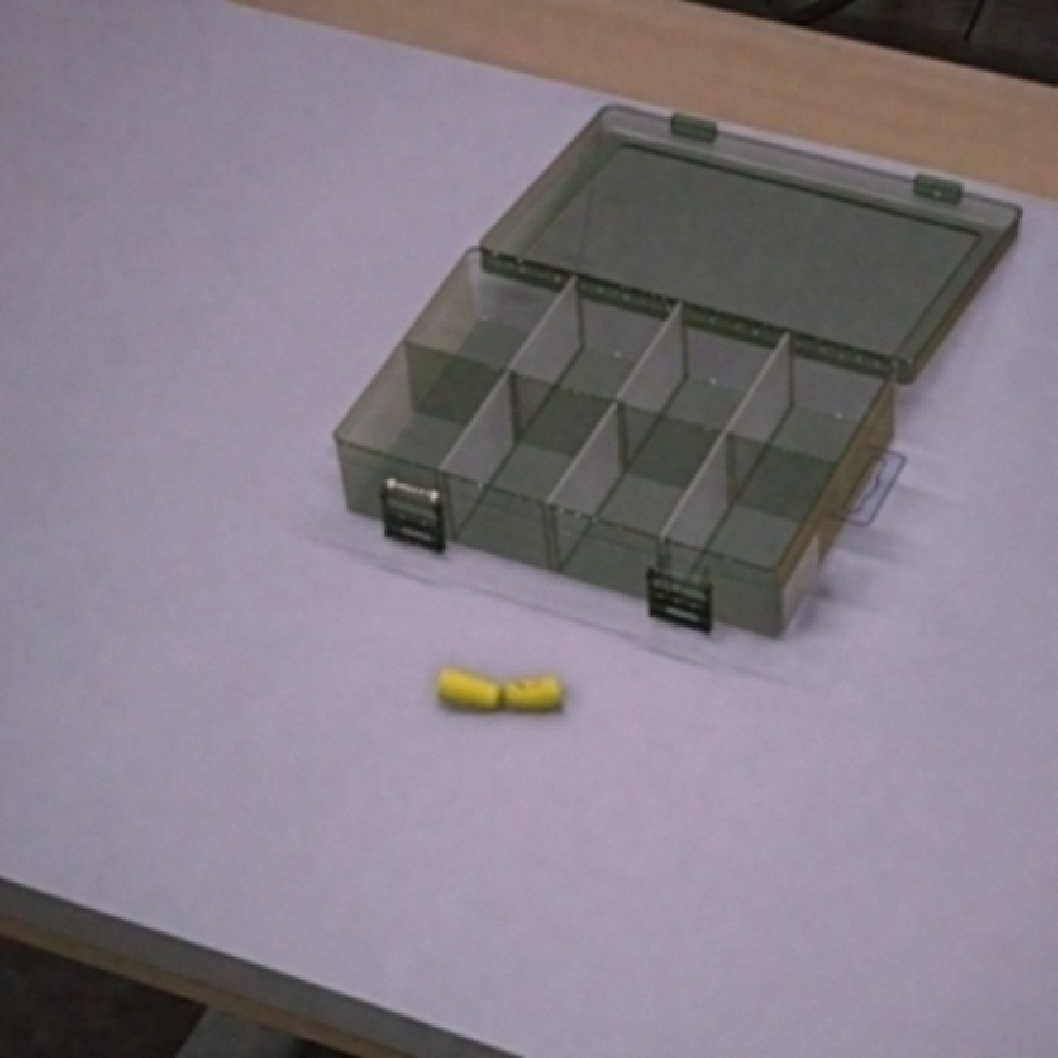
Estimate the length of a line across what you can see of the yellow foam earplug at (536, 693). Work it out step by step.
Physical size ≈ 2.2 cm
Edges: (503, 699), (560, 690)
Size in the image = √((560 - 503)² + (699 - 690)²) = 58 px
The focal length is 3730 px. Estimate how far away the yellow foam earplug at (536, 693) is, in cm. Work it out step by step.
Distance = focal length · physical size / size in the image = 3730 · 2.2 / 58 = 141.5 cm
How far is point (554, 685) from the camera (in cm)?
143.5
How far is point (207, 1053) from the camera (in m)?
2.10
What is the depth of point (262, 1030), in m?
2.10
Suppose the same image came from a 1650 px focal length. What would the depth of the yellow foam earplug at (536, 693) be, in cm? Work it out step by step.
Distance = focal length · physical size / size in the image = 1650 · 2.2 / 58 = 62.6 cm
